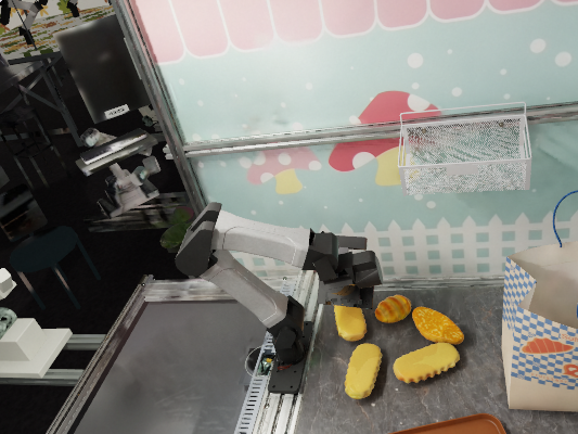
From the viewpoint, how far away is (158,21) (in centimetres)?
117.9

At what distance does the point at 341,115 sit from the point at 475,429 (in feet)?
2.281

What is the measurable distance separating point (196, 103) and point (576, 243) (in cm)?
85.7

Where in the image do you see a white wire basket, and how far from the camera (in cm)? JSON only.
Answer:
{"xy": [472, 166], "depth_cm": 102.4}

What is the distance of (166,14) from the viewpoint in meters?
1.167

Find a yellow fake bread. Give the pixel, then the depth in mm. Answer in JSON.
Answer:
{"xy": [439, 357], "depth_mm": 1113}

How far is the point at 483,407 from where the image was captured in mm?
1037

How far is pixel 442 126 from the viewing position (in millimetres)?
1126

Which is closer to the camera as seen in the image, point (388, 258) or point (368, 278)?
point (368, 278)

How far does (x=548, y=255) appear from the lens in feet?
3.216

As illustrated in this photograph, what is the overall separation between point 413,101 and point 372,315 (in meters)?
0.511

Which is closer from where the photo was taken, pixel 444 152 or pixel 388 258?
pixel 444 152

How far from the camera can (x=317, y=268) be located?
3.384 ft

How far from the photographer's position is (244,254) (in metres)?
1.516

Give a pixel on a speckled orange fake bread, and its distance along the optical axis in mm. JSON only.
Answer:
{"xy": [441, 324], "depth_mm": 1175}

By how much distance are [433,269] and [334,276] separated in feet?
1.546

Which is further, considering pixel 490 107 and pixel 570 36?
pixel 490 107

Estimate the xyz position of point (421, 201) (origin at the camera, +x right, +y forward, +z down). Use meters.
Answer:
(0.317, 1.290, -0.038)

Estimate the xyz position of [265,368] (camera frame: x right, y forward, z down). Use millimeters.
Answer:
(-56, 1268, 353)

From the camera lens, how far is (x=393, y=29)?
1076mm
